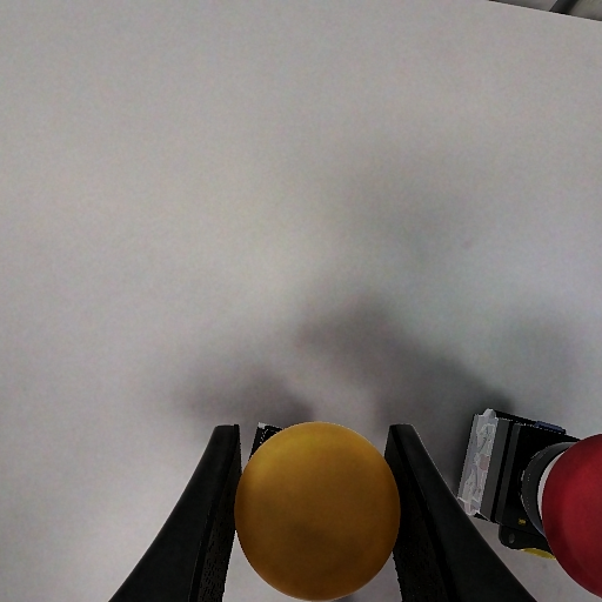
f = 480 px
Query: Pick the farther one: the spot at pixel (597, 528) or the spot at pixel (193, 589).
Result: The farther one is the spot at pixel (597, 528).
Query: For the spot at pixel (514, 521) and the spot at pixel (437, 504), whose distance to the camera is larger?
Result: It's the spot at pixel (514, 521).
Query: Give me the depth of the spot at pixel (260, 481).
Result: It's about 4.2 inches away.
Query: Give the depth of the spot at pixel (202, 513) relative to the camera.
Result: The camera is 3.8 inches from the spot at pixel (202, 513).
Query: How far do you reckon the spot at pixel (320, 561) is from the spot at pixel (202, 513)?
Result: Around 1.1 inches.
Query: please estimate depth for the spot at pixel (320, 561)
Result: Depth: 4.1 inches.
Query: How far is the spot at pixel (260, 481) from the spot at pixel (514, 521)?
Result: Roughly 3.4 inches.
